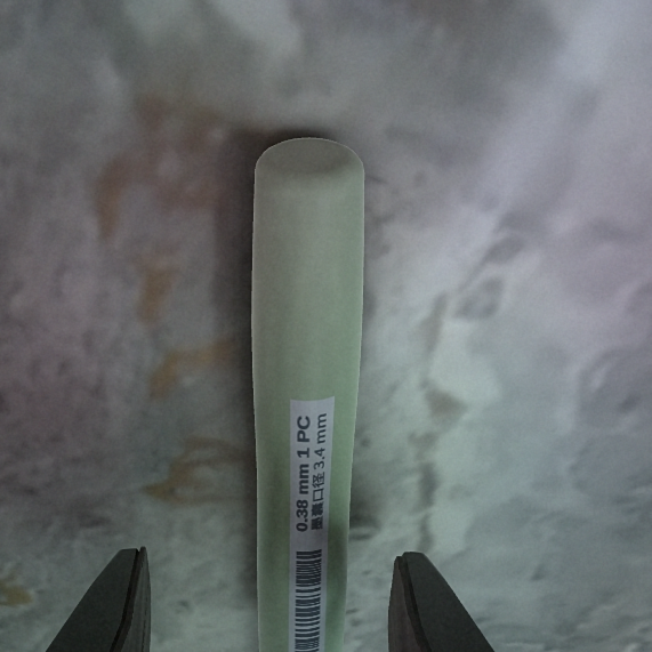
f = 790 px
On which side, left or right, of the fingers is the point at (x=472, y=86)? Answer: right
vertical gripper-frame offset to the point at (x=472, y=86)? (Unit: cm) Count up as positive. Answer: +6.4
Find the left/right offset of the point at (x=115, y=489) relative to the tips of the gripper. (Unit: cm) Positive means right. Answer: -2.0
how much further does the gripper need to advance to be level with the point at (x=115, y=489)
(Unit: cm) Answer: 0.9
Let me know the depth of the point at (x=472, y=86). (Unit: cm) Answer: 7.3
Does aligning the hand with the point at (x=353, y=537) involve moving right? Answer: Yes.
